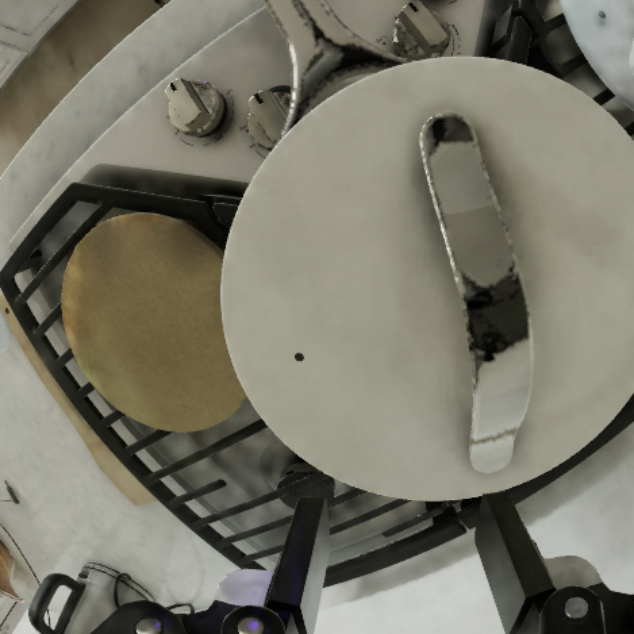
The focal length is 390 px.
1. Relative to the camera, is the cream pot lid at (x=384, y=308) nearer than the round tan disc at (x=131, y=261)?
yes
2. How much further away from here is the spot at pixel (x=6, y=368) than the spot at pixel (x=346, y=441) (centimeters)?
roughly 23 centimeters
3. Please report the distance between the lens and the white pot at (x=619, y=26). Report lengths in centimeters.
roughly 13 centimeters
